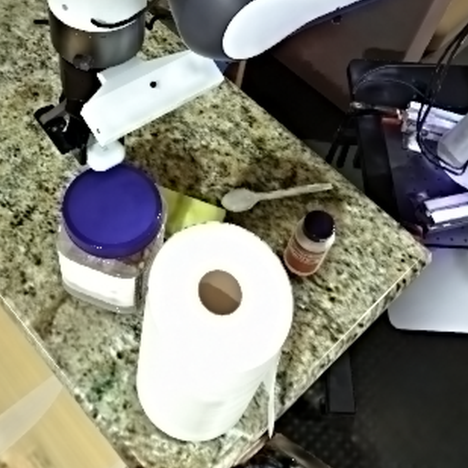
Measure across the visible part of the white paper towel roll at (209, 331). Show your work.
Real size: about 13.8 cm
Opposite edges: (142, 324), (286, 341)
Apparent size = sqrt((286 - 142)^2 + (341 - 324)^2) = 145 px
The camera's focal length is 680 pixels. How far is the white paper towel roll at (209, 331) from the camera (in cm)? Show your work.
Distance = focal length * real size / apparent size = 680 * 13.8 / 145 = 64.7 cm
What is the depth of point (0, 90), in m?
1.08
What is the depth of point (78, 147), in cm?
72.9
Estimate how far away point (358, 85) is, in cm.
141.7
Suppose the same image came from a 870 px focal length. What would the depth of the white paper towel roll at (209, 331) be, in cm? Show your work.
Distance = focal length * real size / apparent size = 870 * 13.8 / 145 = 82.8 cm
